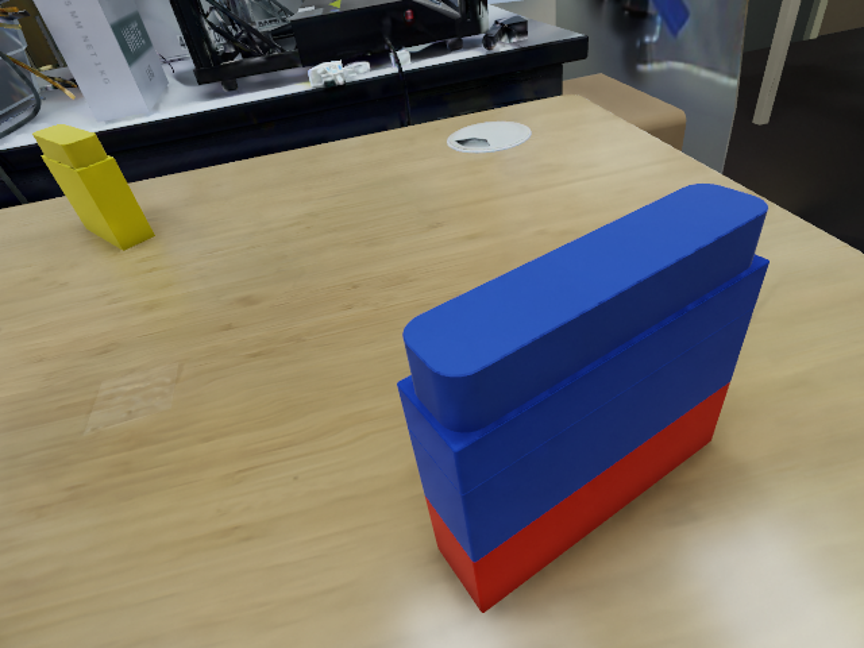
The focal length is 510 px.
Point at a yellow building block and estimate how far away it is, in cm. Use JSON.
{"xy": [104, 191], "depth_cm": 43.8}
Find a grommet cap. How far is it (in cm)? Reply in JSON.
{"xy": [505, 131], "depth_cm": 57.0}
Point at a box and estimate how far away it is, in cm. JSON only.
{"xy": [115, 69], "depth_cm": 68.1}
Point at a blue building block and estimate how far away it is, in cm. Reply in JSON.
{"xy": [551, 466], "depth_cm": 15.6}
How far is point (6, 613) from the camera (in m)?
0.209
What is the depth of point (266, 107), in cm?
70.3
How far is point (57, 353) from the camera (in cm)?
35.2
